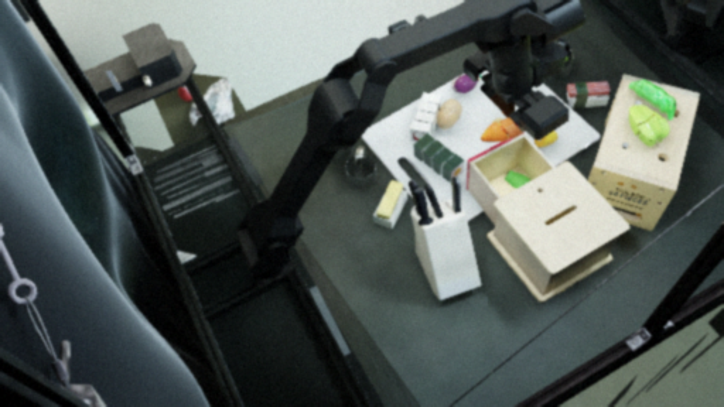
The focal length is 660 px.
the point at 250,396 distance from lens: 1.03 meters
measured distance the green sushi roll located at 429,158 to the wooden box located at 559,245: 0.30 meters
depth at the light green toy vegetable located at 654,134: 1.03 meters
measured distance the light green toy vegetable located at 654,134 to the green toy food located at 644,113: 0.04 meters
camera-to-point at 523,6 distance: 0.81 meters
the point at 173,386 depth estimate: 0.62 meters
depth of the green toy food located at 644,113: 1.04 meters
